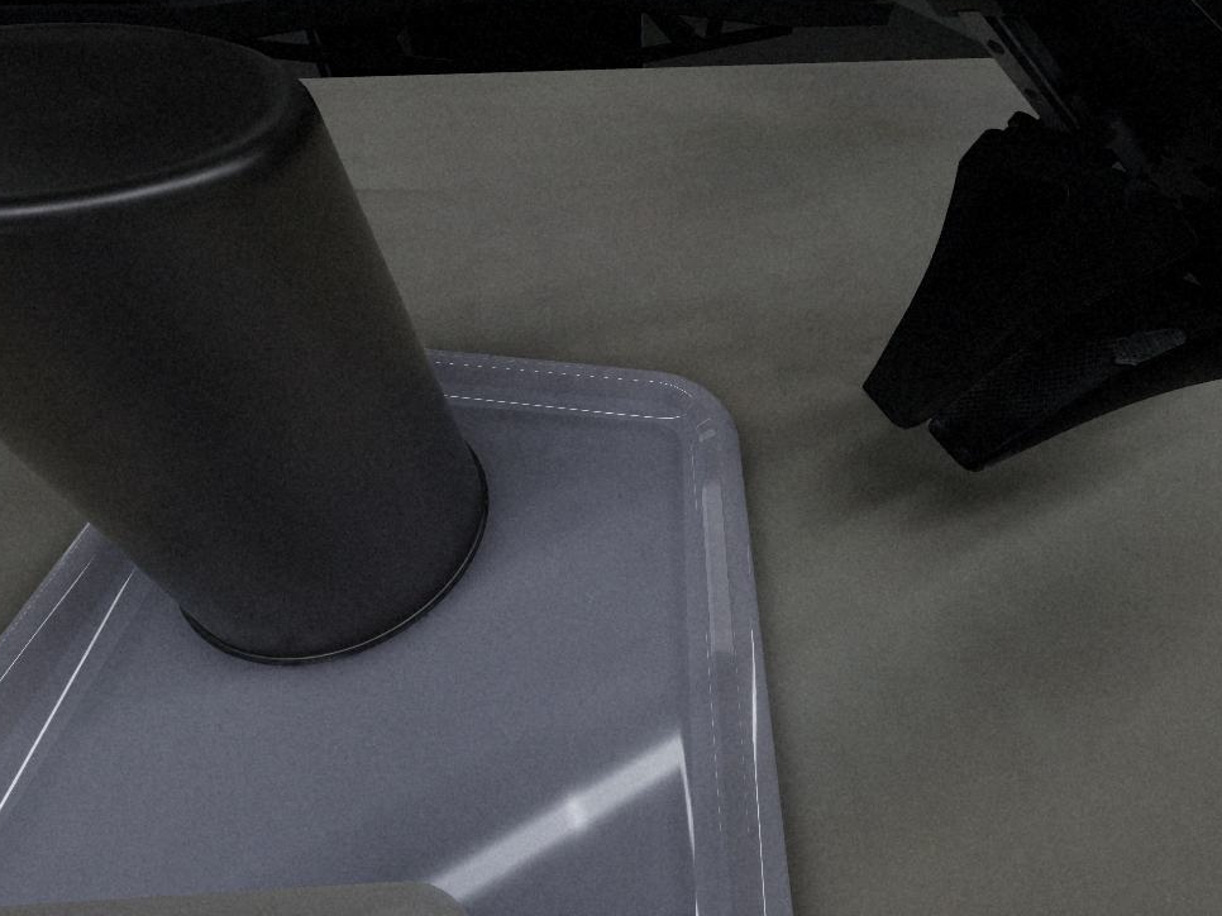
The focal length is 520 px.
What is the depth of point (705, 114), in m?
0.413
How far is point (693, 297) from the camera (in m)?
0.266
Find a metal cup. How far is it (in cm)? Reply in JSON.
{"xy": [182, 273], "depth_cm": 6.8}
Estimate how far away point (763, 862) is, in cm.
12.0
